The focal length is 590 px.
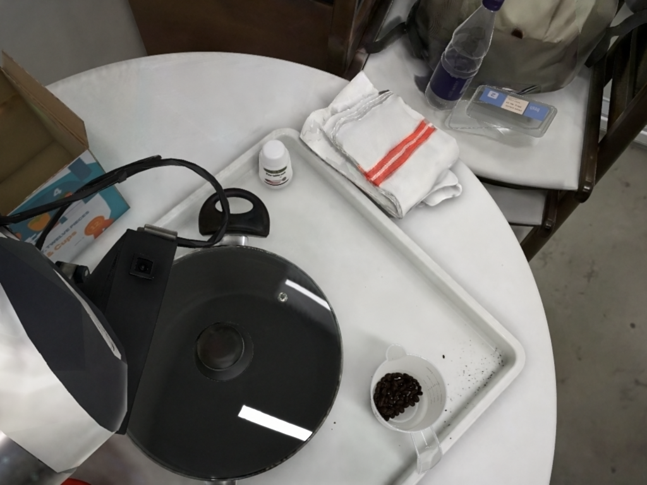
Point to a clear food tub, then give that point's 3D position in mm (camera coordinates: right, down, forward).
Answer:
(520, 112), at (332, -218, 995)

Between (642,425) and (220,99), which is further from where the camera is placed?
(642,425)

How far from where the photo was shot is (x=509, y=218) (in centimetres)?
115.7

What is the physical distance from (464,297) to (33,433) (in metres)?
0.574

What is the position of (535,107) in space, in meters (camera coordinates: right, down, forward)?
(0.356, -0.227, 0.994)

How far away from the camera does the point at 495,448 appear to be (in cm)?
70.2

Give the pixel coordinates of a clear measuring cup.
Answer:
(421,415)

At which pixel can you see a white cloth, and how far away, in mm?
(438, 194), 802 mm

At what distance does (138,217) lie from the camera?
79.4 cm

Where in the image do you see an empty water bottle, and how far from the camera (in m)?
(463, 70), 0.983 m

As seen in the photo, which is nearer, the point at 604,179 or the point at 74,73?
the point at 74,73

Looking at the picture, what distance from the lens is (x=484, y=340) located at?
2.439 feet

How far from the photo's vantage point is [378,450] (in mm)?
693

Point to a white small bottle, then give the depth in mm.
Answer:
[277,170], 768 mm

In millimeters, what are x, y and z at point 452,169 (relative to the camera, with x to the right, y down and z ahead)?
(183, -103, 836)

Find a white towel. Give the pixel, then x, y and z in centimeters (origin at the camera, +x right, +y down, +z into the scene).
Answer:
(370,144), at (6.2, -13.0, 78.5)

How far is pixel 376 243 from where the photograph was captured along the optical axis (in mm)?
787

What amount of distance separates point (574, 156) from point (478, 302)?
41.2 centimetres

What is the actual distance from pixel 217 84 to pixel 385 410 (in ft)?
1.709

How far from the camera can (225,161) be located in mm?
829

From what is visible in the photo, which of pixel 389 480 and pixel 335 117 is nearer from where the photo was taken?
pixel 389 480

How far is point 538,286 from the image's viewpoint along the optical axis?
1.571 m

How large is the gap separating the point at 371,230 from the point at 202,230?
23.3cm
